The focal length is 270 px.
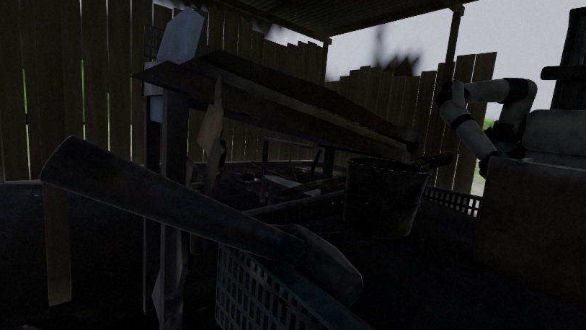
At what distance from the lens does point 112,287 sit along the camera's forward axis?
1.158 meters

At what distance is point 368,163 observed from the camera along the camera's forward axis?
74.5 centimetres

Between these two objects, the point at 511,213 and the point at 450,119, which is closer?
the point at 511,213

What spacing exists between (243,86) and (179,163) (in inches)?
8.44

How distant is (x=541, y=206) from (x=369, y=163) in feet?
1.252

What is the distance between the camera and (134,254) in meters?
1.371

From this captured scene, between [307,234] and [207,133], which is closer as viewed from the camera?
[307,234]

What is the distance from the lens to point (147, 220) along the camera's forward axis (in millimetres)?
969

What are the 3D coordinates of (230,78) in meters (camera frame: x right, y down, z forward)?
(-0.130, -0.184, 0.582)

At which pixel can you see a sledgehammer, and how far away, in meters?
(99, 180), 0.257 meters

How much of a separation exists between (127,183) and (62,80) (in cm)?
96.3

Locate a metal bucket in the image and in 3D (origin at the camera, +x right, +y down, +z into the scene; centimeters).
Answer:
[385,183], at (20.7, 4.0, 57.4)

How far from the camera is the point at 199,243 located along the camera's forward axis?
553 millimetres

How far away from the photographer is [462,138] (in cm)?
76.9

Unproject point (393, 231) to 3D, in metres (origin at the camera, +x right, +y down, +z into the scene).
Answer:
(0.233, 0.153, 0.601)

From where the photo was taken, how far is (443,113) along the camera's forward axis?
2.684ft

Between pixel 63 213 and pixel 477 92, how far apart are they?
1492mm

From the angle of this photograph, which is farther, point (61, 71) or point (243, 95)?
point (61, 71)

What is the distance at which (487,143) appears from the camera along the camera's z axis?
710mm
